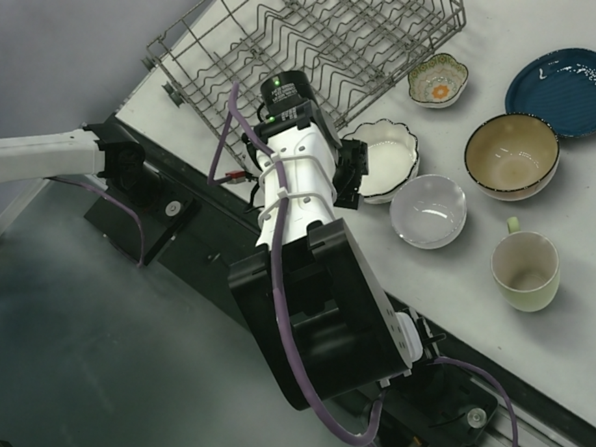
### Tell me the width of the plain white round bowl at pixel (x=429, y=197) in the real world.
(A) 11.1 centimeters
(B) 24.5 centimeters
(A) 11.1 centimeters

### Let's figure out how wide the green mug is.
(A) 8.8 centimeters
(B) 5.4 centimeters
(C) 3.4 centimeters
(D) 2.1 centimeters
(A) 8.8 centimeters

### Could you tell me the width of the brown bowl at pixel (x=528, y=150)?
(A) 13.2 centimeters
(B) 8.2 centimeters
(A) 13.2 centimeters

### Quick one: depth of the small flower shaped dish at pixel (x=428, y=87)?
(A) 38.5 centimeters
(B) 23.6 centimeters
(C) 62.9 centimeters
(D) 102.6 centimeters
(D) 102.6 centimeters

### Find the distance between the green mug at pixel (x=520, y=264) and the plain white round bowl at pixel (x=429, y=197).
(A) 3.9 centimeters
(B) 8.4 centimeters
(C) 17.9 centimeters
(C) 17.9 centimeters

